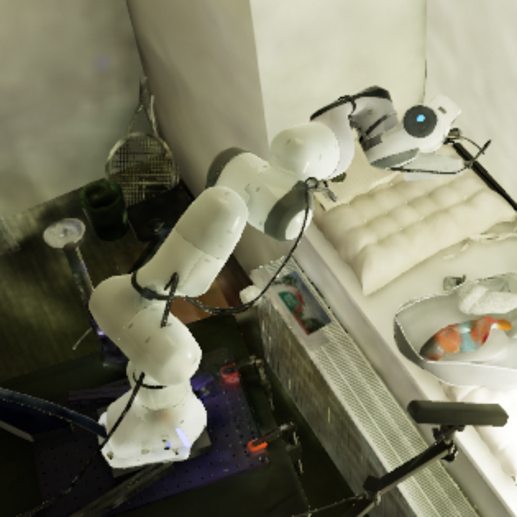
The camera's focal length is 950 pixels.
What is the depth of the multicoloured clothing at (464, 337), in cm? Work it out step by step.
True span ≈ 21.5 cm
Edge pixels: (420, 349), (512, 324)
Apparent span = √((512 − 420)² + (349 − 324)²) = 95 px
Depth = focal length × true span / apparent span = 950 × 21.5 / 95 = 215.0 cm
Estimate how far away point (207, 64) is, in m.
2.531
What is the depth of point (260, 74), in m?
2.185
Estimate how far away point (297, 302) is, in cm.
248.3
